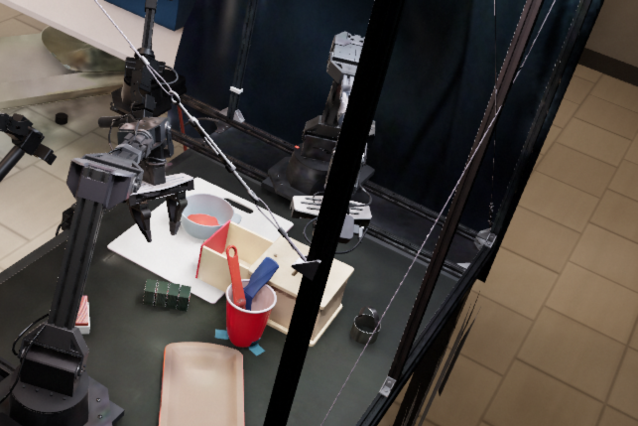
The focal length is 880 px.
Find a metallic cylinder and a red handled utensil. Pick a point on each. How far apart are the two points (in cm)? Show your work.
Metallic cylinder: pixel (359, 339), depth ≈ 176.3 cm
Red handled utensil: pixel (238, 299), depth ≈ 167.4 cm
Gap across the image ≈ 25.5 cm
Depth gap = 176.3 − 167.4 = 8.9 cm
Distance = √(gap across the image² + depth gap²) = √(25.5² + 8.9²) = 27.0 cm
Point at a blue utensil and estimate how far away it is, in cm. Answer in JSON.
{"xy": [269, 270], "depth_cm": 168.4}
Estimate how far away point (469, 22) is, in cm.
192.0
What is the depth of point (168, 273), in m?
1.831
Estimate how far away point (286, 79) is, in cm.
224.1
